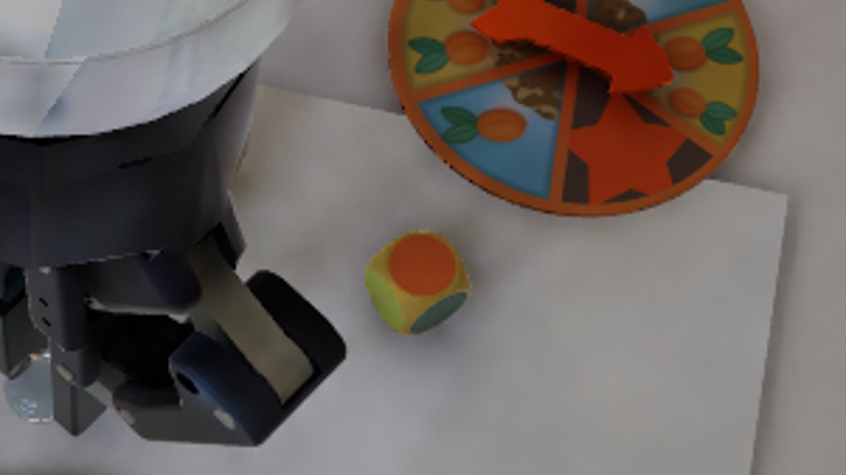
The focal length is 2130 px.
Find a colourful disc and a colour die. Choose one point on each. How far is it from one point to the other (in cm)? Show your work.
Colourful disc: at (600, 77), depth ≈ 55.5 cm
Colour die: at (397, 276), depth ≈ 51.2 cm
Difference in the image plane ≈ 8.0 cm
Depth difference = 55.5 - 51.2 = 4.3 cm
Straight-line distance = √(difference in the image plane² + depth difference²) = √(8.0² + 4.3²) = 9.1 cm
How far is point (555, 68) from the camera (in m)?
0.555
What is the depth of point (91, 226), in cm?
35.8
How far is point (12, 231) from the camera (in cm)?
35.9
